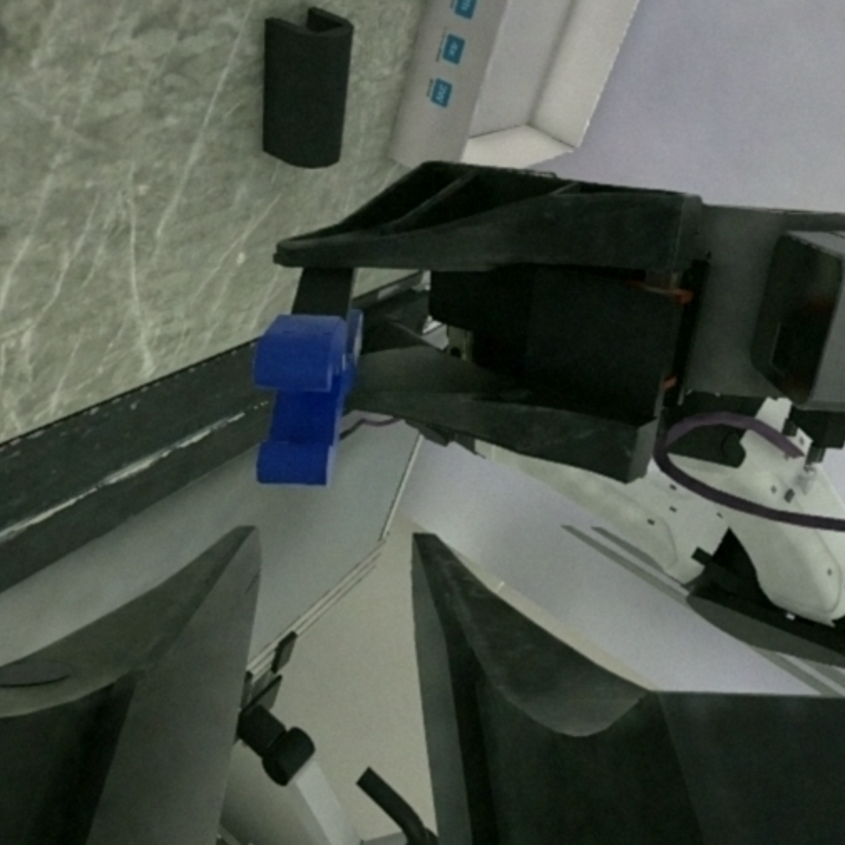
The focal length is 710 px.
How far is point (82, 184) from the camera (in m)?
0.35
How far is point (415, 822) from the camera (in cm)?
89.8
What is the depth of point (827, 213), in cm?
20.6
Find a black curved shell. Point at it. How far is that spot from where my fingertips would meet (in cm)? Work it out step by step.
Where the fingertips would meet: pixel (321, 520), depth ≈ 14.2 cm
Black curved shell: pixel (318, 117), depth ≈ 41.3 cm
Forward = object depth - fingertip depth = 41.3 - 14.2 = 27.1 cm
Right of the fingertips ≈ -2.0 cm
Down from the fingertips ≈ -18.9 cm
Straight-line distance = √(forward² + right² + down²) = √(27.1² + (-2.0)² + (-18.9)²) = 33.1 cm
